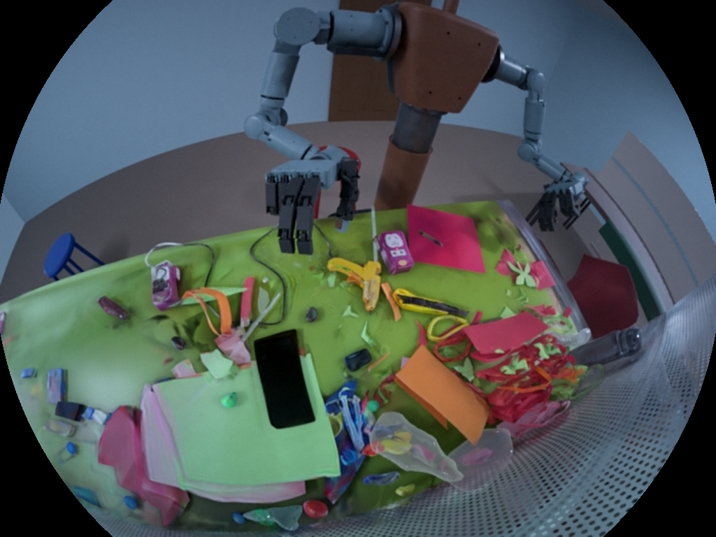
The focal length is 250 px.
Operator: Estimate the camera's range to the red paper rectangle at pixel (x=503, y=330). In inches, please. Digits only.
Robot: 18.9
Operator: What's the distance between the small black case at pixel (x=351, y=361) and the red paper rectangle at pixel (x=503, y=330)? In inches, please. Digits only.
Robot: 13.3
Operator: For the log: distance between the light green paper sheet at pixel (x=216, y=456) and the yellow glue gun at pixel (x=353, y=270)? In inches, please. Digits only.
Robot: 17.5
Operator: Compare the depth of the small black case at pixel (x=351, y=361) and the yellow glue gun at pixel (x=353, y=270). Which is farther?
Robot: yellow glue gun
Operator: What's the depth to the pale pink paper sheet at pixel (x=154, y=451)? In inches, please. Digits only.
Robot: 10.1
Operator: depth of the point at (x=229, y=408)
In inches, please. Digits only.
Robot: 13.6
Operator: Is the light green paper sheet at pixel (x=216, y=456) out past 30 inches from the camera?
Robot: no
